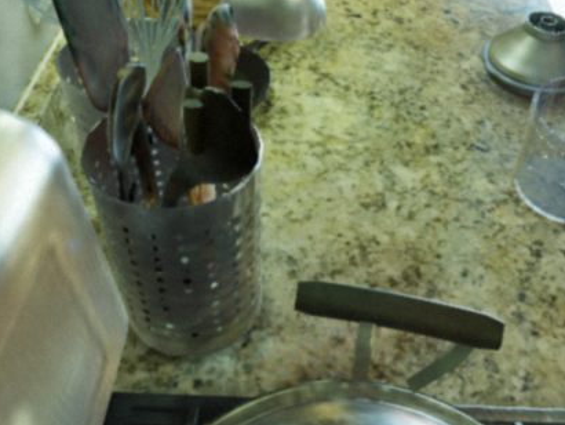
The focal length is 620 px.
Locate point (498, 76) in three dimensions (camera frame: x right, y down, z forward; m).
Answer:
(0.278, -0.175, 0.784)

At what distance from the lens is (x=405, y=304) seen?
40.2cm

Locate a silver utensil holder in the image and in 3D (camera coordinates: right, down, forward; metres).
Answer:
(240, 286), at (-0.032, 0.057, 0.481)

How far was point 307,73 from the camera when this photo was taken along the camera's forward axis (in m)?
0.82

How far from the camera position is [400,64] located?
0.85m

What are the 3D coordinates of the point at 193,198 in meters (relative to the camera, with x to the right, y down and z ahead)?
(-0.069, -0.011, 0.489)

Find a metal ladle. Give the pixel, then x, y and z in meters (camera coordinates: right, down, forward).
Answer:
(266, 7), at (-0.011, -0.156, 0.480)

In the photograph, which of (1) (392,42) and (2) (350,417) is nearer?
(2) (350,417)

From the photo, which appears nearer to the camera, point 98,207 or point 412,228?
point 98,207

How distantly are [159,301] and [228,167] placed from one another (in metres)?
0.19

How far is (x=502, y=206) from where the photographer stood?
0.66 metres

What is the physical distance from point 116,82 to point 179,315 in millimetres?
201

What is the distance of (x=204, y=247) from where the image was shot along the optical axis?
425mm

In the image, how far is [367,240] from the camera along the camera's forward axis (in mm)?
620

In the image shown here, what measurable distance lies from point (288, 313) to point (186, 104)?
307 millimetres

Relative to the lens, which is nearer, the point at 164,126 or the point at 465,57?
the point at 164,126

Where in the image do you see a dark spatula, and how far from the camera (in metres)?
(98, 8), 0.393 metres

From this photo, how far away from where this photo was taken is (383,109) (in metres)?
0.77

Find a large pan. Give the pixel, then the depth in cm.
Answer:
(327, 305), 40.0 cm

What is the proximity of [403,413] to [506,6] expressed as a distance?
0.80 meters

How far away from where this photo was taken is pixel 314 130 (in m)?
0.74

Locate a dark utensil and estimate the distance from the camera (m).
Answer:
(212, 134), 0.293 m
